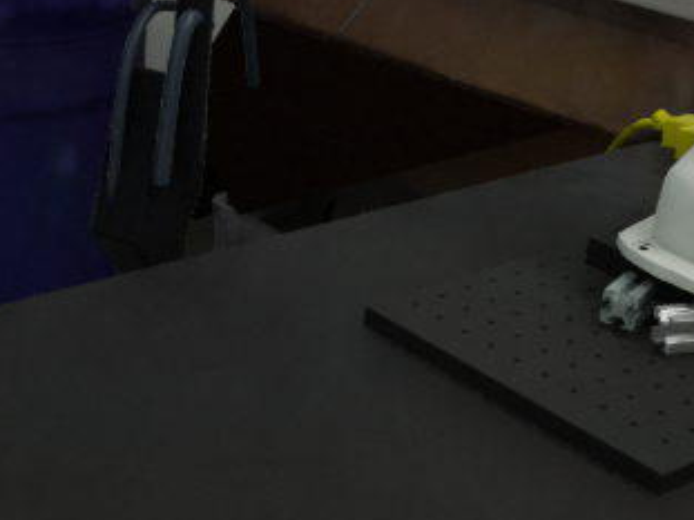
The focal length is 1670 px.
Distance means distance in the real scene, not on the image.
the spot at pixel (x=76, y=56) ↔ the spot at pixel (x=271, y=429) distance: 1380mm
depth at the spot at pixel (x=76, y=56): 2328mm
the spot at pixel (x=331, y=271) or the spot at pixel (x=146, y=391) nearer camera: The spot at pixel (x=146, y=391)
